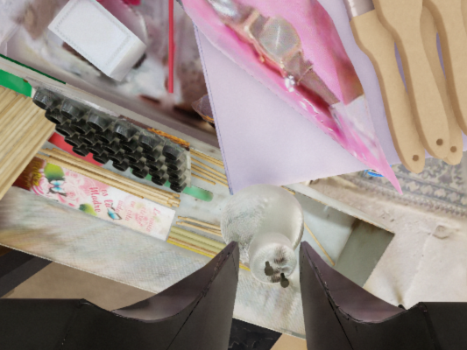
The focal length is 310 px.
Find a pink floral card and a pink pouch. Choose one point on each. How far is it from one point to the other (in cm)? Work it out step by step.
Pink floral card: at (93, 191), depth ≈ 36.9 cm
Pink pouch: at (267, 11), depth ≈ 17.3 cm
Gap across the image ≈ 23.2 cm
Depth gap = 36.9 − 17.3 = 19.6 cm
Distance = √(gap across the image² + depth gap²) = √(23.2² + 19.6²) = 30.4 cm
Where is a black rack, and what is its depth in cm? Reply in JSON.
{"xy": [169, 163], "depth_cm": 30.3}
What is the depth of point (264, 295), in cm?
37.9
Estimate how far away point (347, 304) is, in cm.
7.6
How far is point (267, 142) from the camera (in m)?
0.202
